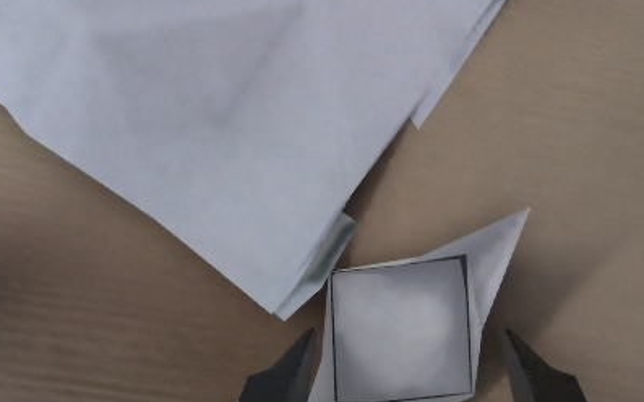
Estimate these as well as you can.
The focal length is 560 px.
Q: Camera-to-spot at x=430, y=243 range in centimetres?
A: I'd estimate 19.7 cm.
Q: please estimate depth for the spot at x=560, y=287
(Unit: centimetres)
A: 18.9 cm.
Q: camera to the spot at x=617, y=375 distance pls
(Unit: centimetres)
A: Its depth is about 18.5 cm.
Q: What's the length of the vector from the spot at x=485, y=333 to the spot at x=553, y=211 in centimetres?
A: Estimated: 5.0 cm.
